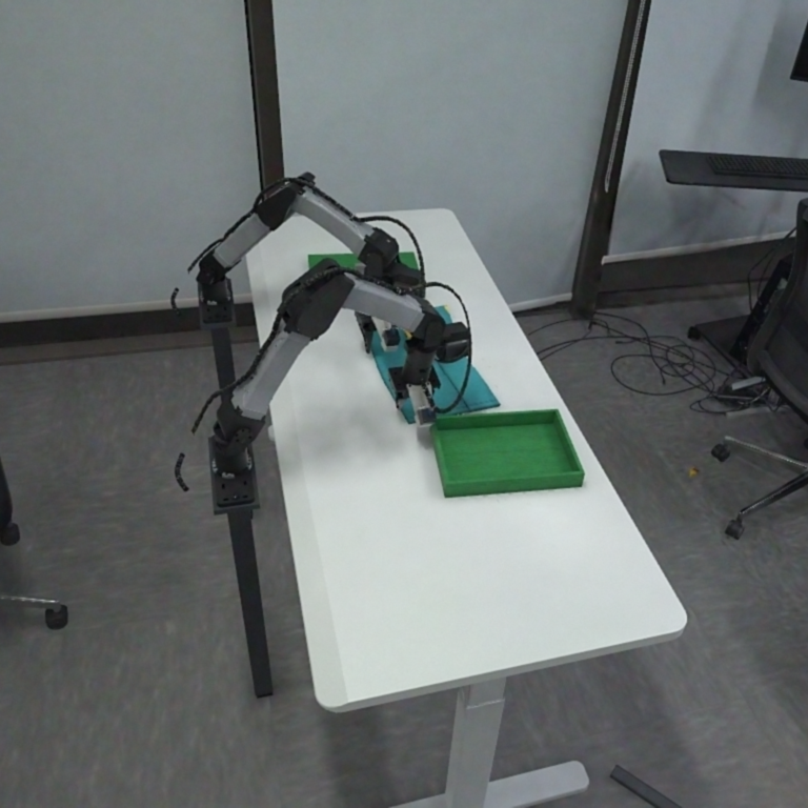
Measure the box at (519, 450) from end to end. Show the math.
True size: about 29.4 cm
Endpoints: (435, 457), (573, 446)
Apparent size = sqrt((573 - 435)^2 + (457 - 446)^2) = 138 px
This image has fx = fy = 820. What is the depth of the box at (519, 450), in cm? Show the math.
Depth = focal length * true size / apparent size = 820 * 29.4 / 138 = 174.7 cm
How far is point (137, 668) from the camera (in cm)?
211.6
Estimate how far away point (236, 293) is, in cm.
308.6
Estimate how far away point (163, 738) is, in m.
1.979
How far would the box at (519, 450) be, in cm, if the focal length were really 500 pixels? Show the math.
Depth = focal length * true size / apparent size = 500 * 29.4 / 138 = 106.5 cm
